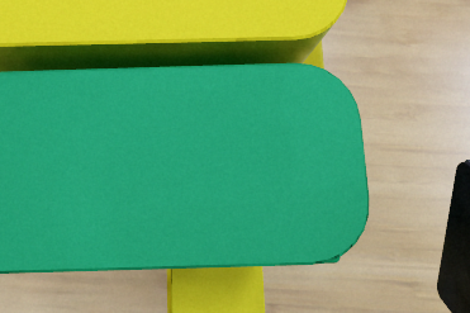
Are my fingertips within 0.1 meters of point (394, 47)?
A) No
B) Yes
A

Find the gripper displacement, left-right and up-down in the camera view, that aligns it with point (150, 284).
A) left by 0.007 meters / up by 0.113 meters
B) left by 0.007 meters / down by 0.113 meters
B

Would the gripper still be short of point (150, 284) after advancing 0.065 meters in the direction it points?
A) Yes
B) No
A

